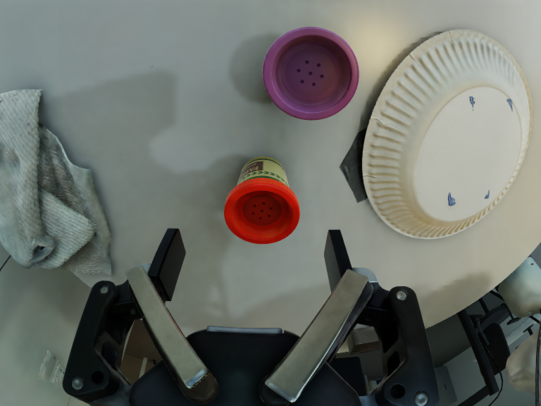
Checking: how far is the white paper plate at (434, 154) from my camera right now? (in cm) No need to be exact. Approximately 18 cm.
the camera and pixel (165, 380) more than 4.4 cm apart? Yes.
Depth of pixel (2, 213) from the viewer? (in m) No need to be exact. Approximately 0.14 m.
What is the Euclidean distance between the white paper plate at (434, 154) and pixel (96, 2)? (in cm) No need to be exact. Approximately 30 cm.
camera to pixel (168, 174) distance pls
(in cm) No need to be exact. Approximately 21 cm.
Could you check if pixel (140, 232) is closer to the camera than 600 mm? Yes.
